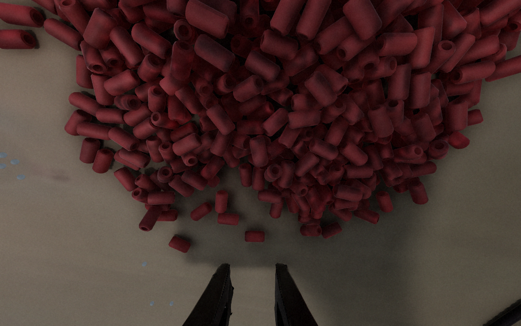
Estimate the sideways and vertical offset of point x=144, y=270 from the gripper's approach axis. Aligning the claw with point x=144, y=270 in the gripper's frame takes 6.6 cm to the left and 2.2 cm down.
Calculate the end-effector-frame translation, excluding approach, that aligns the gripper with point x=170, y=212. Roughly 4.1 cm to the left and 2.4 cm up.
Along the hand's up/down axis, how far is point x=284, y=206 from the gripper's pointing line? Nudge it 2.4 cm up.
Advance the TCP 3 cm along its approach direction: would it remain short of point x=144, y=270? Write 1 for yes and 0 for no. 0
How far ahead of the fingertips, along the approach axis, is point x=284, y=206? 1.9 cm forward.
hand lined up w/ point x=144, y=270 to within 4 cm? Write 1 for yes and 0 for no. 0
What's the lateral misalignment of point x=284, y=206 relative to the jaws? It comes to 1.6 cm to the right.
